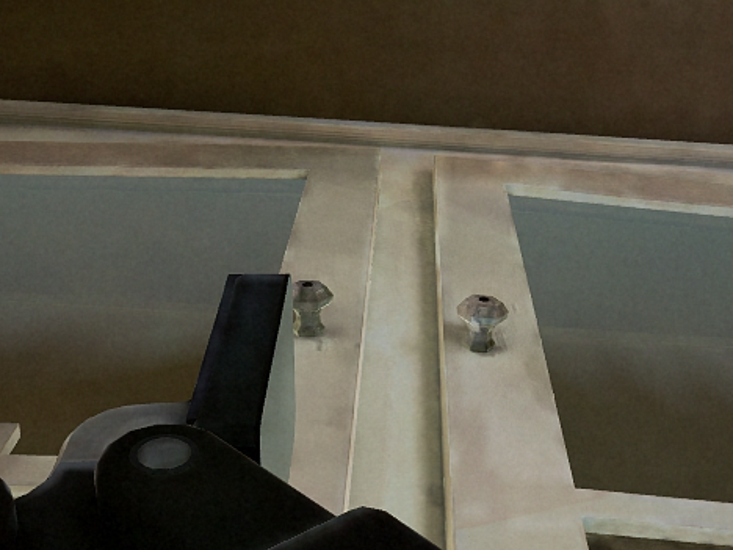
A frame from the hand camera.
(1) In terms of distance from the camera, does pixel column 58, row 494 exceed pixel column 262, row 97?
Solution: no
(2) In three-dimensional space, how far apart are pixel column 102, row 466 and pixel column 409, row 52?
Solution: ~117.3 centimeters
(3) Measure pixel column 572, row 542 to pixel column 516, row 72, straight line.
Solution: I'd say 76.0 centimeters.
(4) Which one is deeper in the image, pixel column 278, row 160 or pixel column 572, row 542?
Solution: Farther: pixel column 278, row 160
(5) Tell me the distance from the camera to pixel column 102, row 466.
Solution: Close to 11.3 centimeters.
(6) What depth would a depth sensor at the camera report for pixel column 516, row 72?
Solution: It's 126.4 centimeters away.
(7) Does the gap between the lens and pixel column 409, row 52 exceed 200 centimeters?
Solution: no
(8) I want to know how far pixel column 58, row 494 is from pixel column 278, row 160.
Solution: Looks like 102.5 centimeters.
